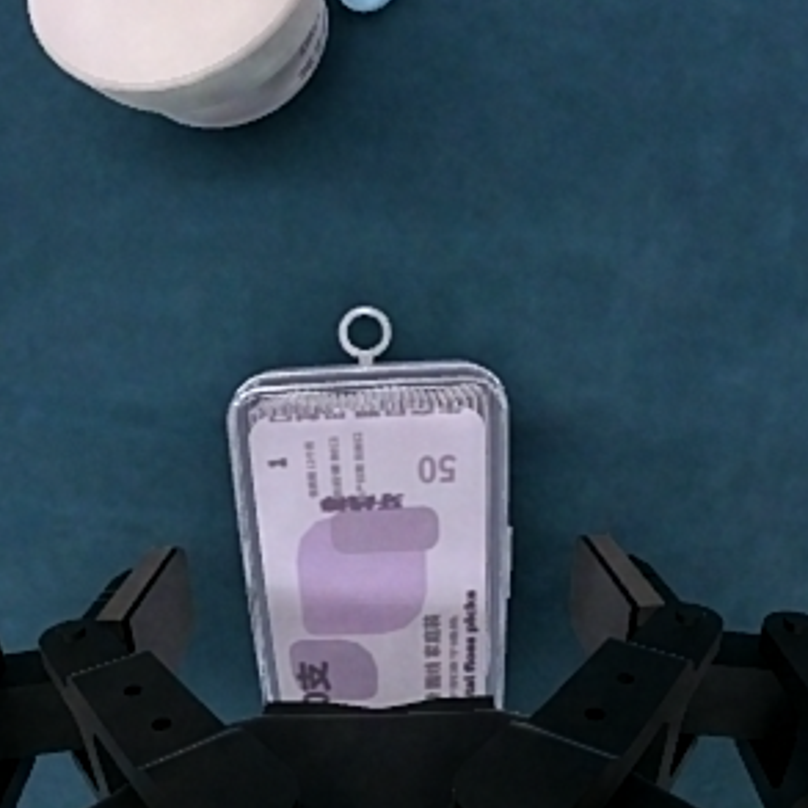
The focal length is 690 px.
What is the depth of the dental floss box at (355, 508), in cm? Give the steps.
True span ≈ 5.7 cm
Edge pixels: (237, 511), (507, 505)
Span in the image = √((507 − 237)² + (511 − 505)²) = 270 px
Depth = focal length × true span ÷ span in the image = 690 × 5.7 ÷ 270 = 14.6 cm
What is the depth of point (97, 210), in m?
0.15
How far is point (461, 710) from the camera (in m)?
0.09
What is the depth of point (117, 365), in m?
0.16
